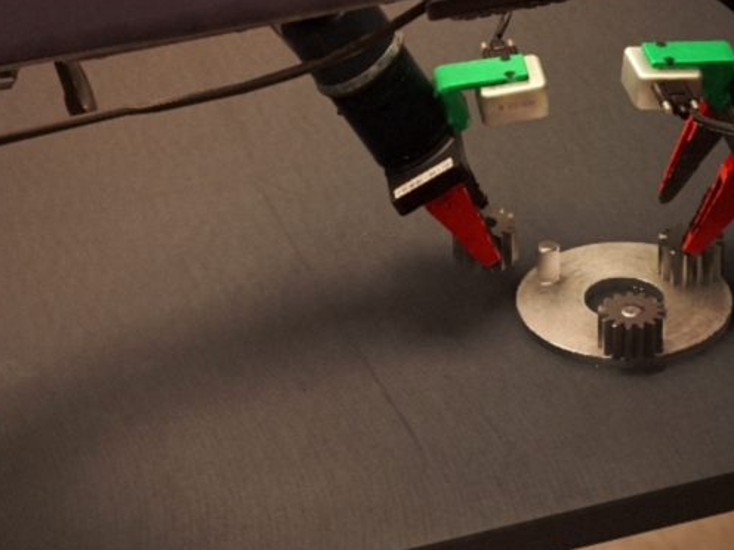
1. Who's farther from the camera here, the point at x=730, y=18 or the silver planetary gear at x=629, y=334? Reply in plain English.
The point at x=730, y=18.
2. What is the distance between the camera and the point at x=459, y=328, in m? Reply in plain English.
It's roughly 1.70 m from the lens.
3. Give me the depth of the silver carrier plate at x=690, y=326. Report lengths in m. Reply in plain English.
The silver carrier plate at x=690, y=326 sits about 1.68 m away.
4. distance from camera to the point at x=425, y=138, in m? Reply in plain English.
1.65 m from the camera.
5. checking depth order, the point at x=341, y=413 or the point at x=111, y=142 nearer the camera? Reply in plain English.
I'd say the point at x=341, y=413.
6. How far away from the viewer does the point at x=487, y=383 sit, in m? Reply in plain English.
Roughly 1.65 m.
